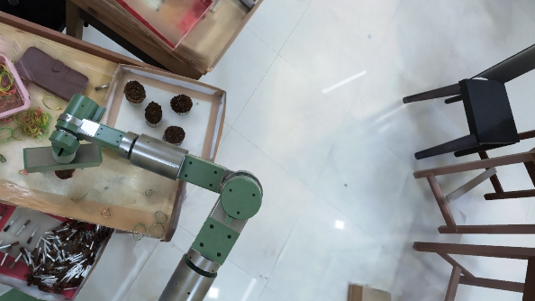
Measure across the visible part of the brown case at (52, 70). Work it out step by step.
Actual size ≈ 9.5 cm
Edge pixels: (43, 89), (59, 60)
Size in the image = √((59 − 43)² + (89 − 60)²) = 33 px
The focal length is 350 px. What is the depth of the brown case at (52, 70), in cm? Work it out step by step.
Depth = focal length × actual size ÷ size in the image = 350 × 9.5 ÷ 33 = 100.8 cm
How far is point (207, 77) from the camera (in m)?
2.03
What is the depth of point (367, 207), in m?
2.27
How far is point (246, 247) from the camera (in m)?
1.89
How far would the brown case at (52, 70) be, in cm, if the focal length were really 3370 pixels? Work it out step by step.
Depth = focal length × actual size ÷ size in the image = 3370 × 9.5 ÷ 33 = 970.2 cm
